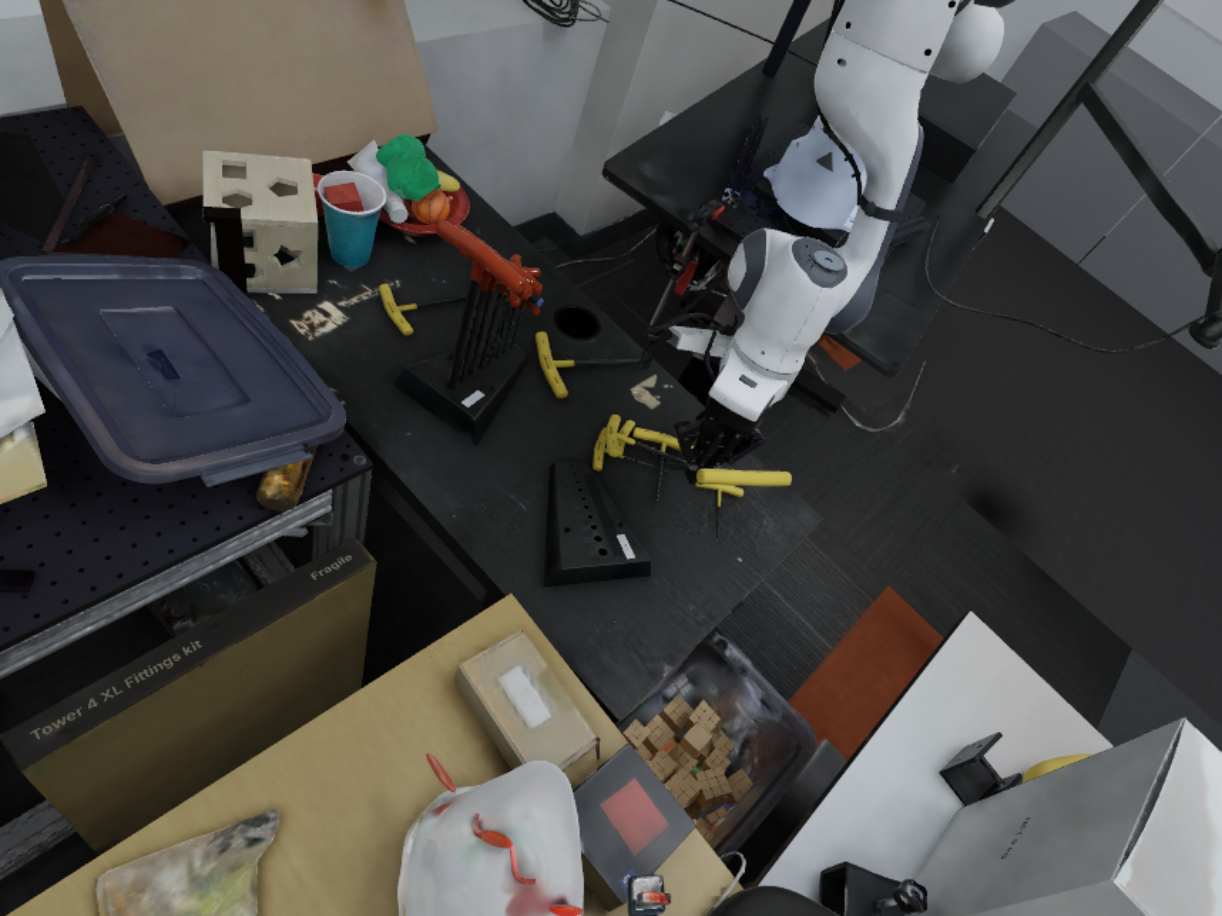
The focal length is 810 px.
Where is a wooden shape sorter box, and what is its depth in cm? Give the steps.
Location: (267, 212)
Opposite edges: (259, 155), (259, 292)
Size in the image = 292 − 155 = 137 px
Real size ≈ 19.4 cm
Depth = focal length × real size / size in the image = 810 × 19.4 / 137 = 114.7 cm
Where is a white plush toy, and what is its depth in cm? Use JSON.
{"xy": [457, 861], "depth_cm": 67.6}
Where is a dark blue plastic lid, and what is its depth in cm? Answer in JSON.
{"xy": [138, 391], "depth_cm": 87.3}
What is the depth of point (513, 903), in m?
0.653
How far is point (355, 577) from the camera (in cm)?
108.5
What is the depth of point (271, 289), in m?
1.207
